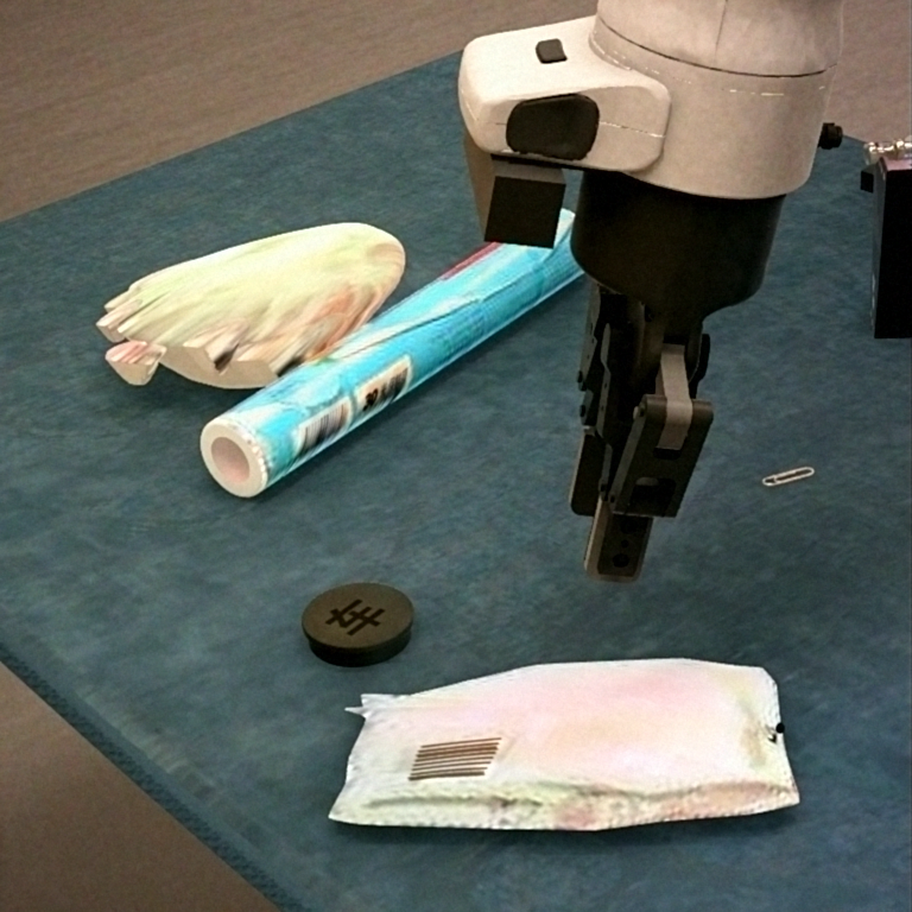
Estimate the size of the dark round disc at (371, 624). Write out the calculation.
Physical size: about 5.2 cm
Opposite edges: (301, 624), (412, 624)
Size in pixels = 412 - 301 = 111 px
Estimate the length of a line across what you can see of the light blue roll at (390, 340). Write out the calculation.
Physical size: about 4.4 cm
Opposite edges: (375, 318), (419, 383)
Size in pixels = sqrt((419 - 375)^2 + (383 - 318)^2) = 78 px
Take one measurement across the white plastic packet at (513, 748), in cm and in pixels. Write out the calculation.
Physical size: about 18.3 cm
Opposite edges: (349, 756), (782, 737)
Size in pixels = sqrt((782 - 349)^2 + (756 - 737)^2) = 433 px
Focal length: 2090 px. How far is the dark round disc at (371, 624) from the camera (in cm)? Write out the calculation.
Distance = focal length * physical size / size in pixels = 2090 * 5.2 / 111 = 97.9 cm
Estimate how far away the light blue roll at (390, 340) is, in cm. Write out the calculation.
Distance = focal length * physical size / size in pixels = 2090 * 4.4 / 78 = 117.9 cm
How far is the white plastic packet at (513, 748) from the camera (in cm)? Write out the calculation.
Distance = focal length * physical size / size in pixels = 2090 * 18.3 / 433 = 88.3 cm
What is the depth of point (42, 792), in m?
2.072
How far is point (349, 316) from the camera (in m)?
1.166
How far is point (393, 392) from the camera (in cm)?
115.2
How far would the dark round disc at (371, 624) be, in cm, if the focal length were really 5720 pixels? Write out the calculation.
Distance = focal length * physical size / size in pixels = 5720 * 5.2 / 111 = 268.0 cm
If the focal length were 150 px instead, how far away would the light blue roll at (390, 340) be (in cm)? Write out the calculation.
Distance = focal length * physical size / size in pixels = 150 * 4.4 / 78 = 8.5 cm
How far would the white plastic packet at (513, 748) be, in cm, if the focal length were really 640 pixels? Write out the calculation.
Distance = focal length * physical size / size in pixels = 640 * 18.3 / 433 = 27.0 cm
